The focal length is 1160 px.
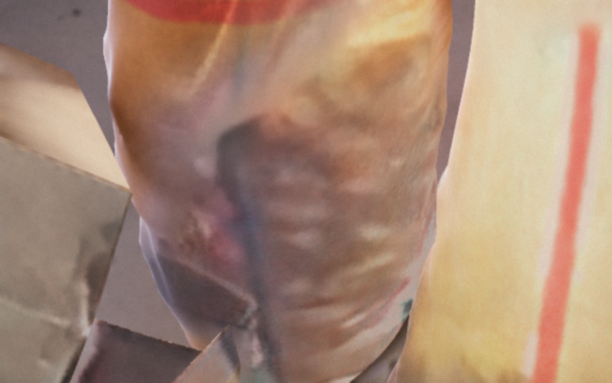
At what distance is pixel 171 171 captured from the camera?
3.019 ft

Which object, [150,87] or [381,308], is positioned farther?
[381,308]

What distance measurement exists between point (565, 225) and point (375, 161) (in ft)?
0.978

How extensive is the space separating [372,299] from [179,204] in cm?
22.9

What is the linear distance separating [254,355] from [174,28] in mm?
343

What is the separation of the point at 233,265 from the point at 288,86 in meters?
0.194

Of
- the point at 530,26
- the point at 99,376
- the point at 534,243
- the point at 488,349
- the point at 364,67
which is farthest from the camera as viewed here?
the point at 99,376

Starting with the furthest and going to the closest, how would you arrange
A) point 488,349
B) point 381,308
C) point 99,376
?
point 381,308 > point 99,376 > point 488,349

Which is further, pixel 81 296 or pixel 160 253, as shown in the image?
pixel 160 253

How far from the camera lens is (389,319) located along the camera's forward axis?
1.131m

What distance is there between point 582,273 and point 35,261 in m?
0.304

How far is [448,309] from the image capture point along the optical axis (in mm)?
767

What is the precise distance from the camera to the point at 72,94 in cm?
85.3

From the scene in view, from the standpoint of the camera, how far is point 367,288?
1067 mm

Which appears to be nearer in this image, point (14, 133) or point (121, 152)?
point (14, 133)

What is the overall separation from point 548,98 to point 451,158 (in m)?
0.135

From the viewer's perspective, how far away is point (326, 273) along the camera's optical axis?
3.322ft

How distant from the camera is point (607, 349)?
659 mm

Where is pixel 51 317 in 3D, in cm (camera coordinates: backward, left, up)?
(-64.0, 14.1, -6.9)

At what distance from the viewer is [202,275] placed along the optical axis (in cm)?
100.8

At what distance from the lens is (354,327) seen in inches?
42.84

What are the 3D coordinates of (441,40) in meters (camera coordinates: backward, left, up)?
(-0.934, -0.109, 0.121)

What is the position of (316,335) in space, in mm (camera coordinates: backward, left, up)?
(-1067, -10, -133)
